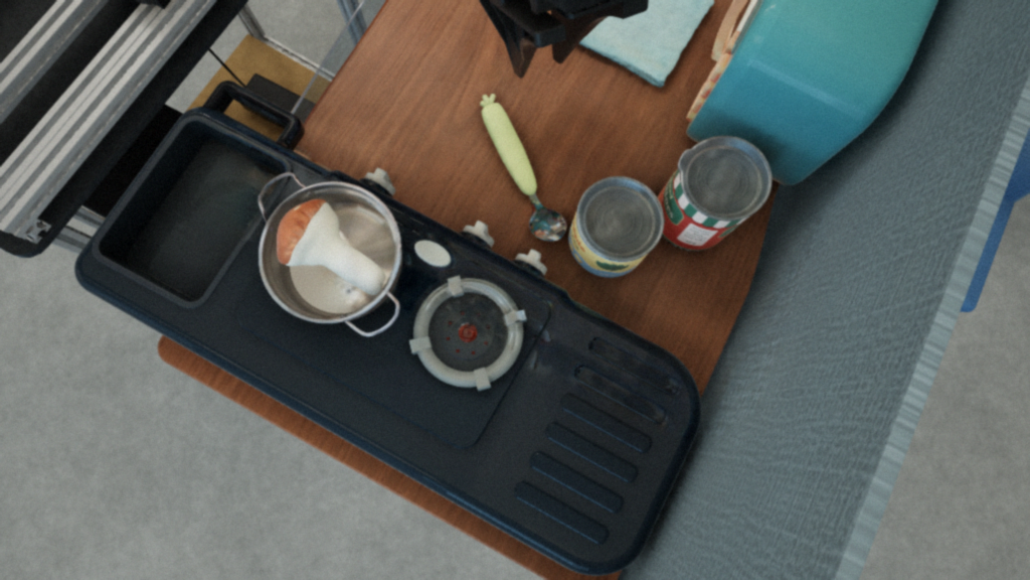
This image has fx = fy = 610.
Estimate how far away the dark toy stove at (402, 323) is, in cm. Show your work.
True size ≈ 47.1 cm
Edges: (139, 171), (674, 480)
Size in pixels = √((674 − 139)² + (480 − 171)²) = 618 px
Depth = focal length × true size ÷ size in pixels = 610 × 47.1 ÷ 618 = 46.5 cm
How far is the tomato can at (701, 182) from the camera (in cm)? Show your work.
True size ≈ 6.7 cm
Edges: (680, 156), (738, 226)
Size in pixels = √((738 − 680)² + (226 − 156)²) = 91 px
Depth = focal length × true size ÷ size in pixels = 610 × 6.7 ÷ 91 = 44.9 cm
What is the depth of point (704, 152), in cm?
45.0
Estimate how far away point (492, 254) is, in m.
0.466
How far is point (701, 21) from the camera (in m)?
0.561
